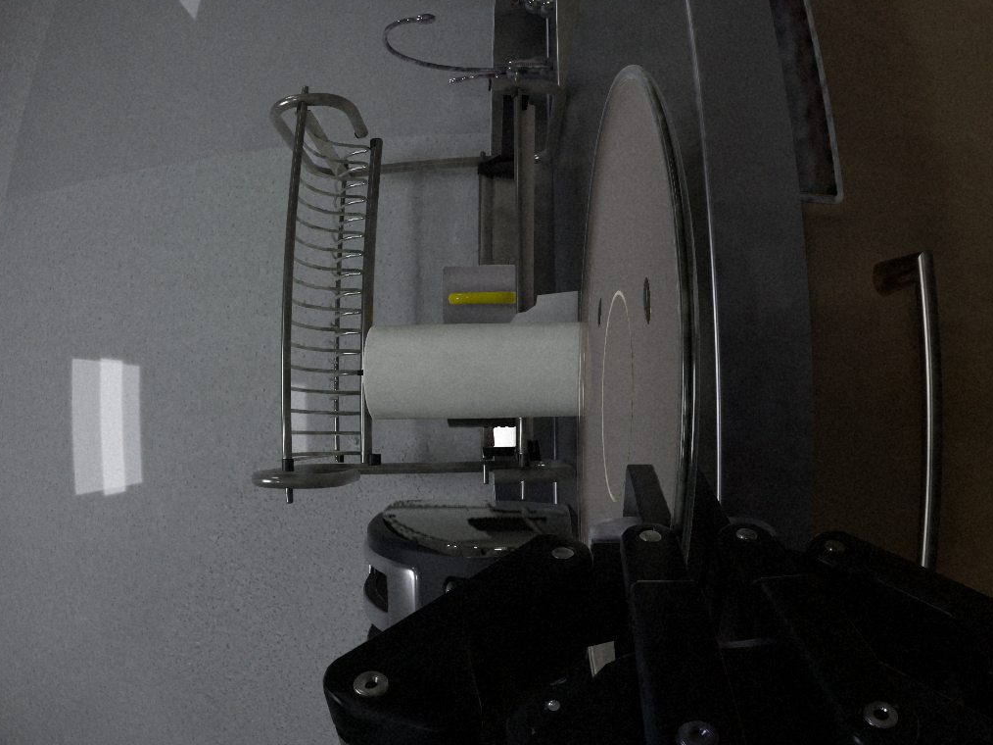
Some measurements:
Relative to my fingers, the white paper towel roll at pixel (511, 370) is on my left.
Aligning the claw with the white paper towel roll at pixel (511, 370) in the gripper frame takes 6.2 centimetres left and 5.3 centimetres down.
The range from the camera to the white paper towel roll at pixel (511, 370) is 50.5 centimetres.
